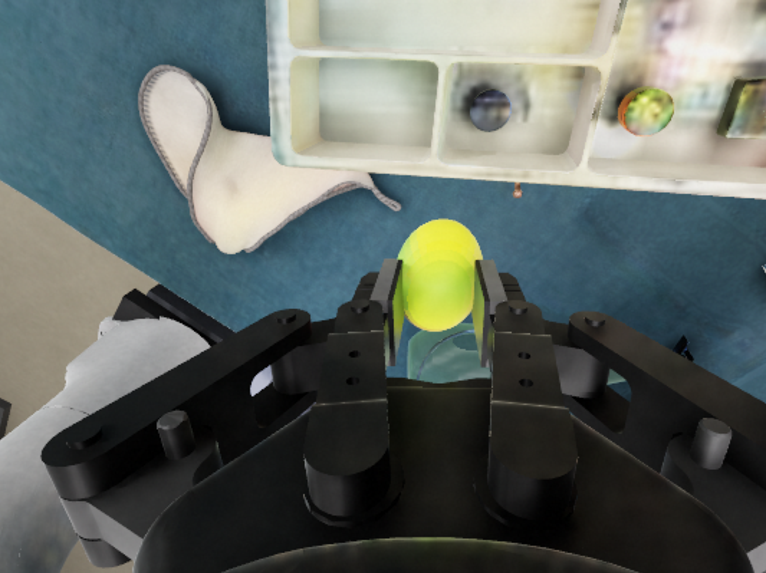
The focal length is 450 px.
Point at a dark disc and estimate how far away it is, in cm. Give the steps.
Position in the image: (486, 118)
Endpoints: (469, 110), (511, 110)
Size in the image = 511 - 469 = 42 px
True size ≈ 1.7 cm
Distance from the camera = focal length · true size / size in the image = 450 · 1.7 / 42 = 18.2 cm
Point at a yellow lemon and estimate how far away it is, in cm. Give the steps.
Position in the image: (431, 289)
Endpoints: (436, 219), (447, 328)
Size in the image = √((447 - 436)² + (328 - 219)²) = 110 px
True size ≈ 3.9 cm
Distance from the camera = focal length · true size / size in the image = 450 · 3.9 / 110 = 16.0 cm
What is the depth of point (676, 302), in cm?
44.6
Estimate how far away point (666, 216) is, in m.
0.408
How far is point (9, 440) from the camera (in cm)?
39.4
